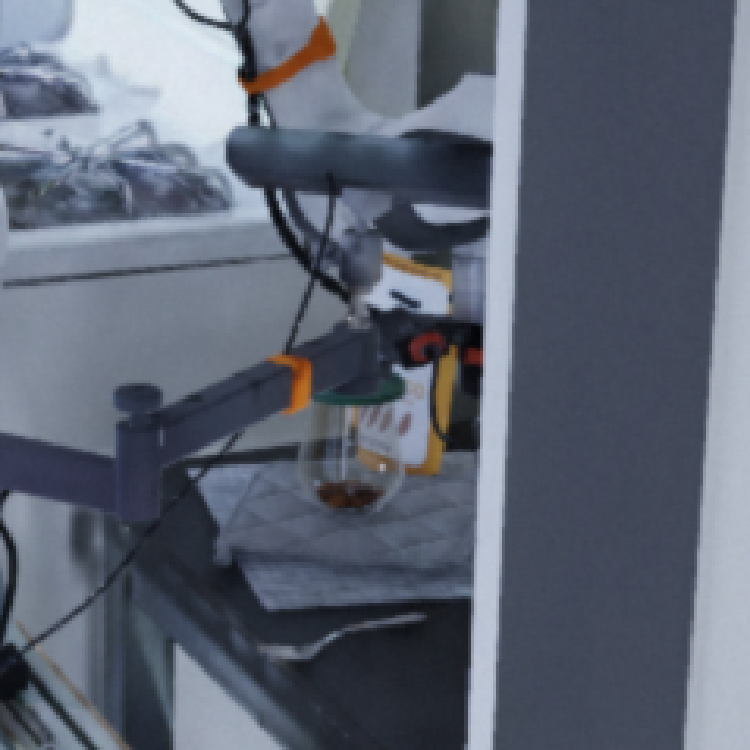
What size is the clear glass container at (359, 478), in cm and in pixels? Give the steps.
Real size ≈ 9.5 cm
Edge pixels: (348, 514), (352, 405)
Size in pixels = √((352 − 348)² + (514 − 405)²) = 109 px
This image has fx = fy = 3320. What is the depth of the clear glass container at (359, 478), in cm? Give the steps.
Distance from the camera = focal length × real size ÷ size in pixels = 3320 × 9.5 ÷ 109 = 289.4 cm
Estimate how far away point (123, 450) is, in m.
1.787
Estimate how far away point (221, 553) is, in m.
2.730
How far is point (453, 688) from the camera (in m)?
2.511
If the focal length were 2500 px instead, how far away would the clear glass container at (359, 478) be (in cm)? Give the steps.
Distance from the camera = focal length × real size ÷ size in pixels = 2500 × 9.5 ÷ 109 = 217.9 cm
